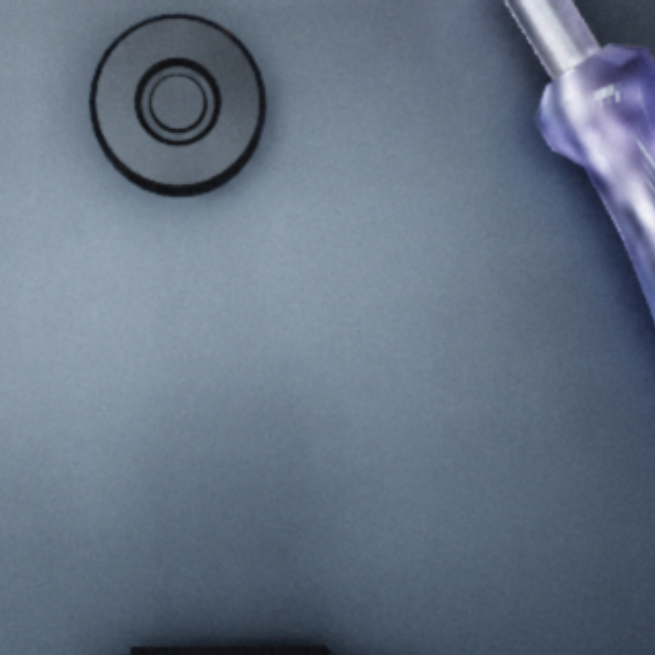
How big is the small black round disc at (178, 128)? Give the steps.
Actual size ≈ 2.0 cm
Endpoints: (178, 15), (178, 196)
Apparent size = 196 − 15 = 181 px
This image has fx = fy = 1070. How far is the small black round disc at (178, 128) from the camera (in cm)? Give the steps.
Depth = focal length × actual size / apparent size = 1070 × 2.0 / 181 = 11.8 cm
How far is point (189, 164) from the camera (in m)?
0.124
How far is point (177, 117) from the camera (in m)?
0.124
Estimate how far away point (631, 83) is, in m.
0.115
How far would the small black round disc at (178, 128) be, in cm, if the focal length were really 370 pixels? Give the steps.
Depth = focal length × actual size / apparent size = 370 × 2.0 / 181 = 4.1 cm
